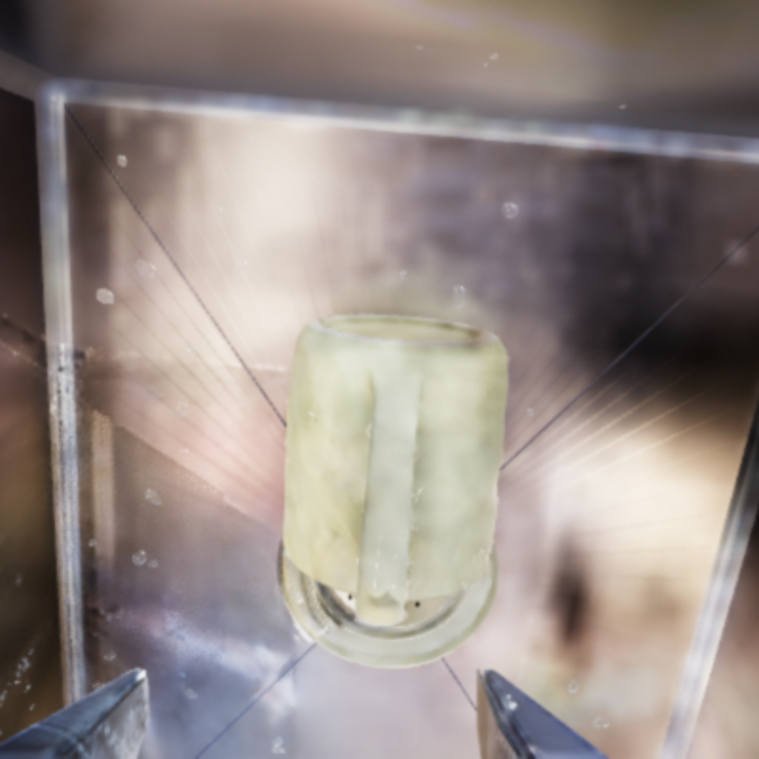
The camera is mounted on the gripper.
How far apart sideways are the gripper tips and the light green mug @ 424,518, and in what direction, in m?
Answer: 0.03 right
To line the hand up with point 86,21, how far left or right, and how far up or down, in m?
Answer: 0.07 left, then 0.15 up
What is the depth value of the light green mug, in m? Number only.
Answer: 0.19
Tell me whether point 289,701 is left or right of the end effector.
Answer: left
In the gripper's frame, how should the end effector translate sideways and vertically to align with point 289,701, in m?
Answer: 0.04 left, then 0.14 down
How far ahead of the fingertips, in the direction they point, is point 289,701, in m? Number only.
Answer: 0.22
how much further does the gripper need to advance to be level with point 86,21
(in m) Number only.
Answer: 0.08
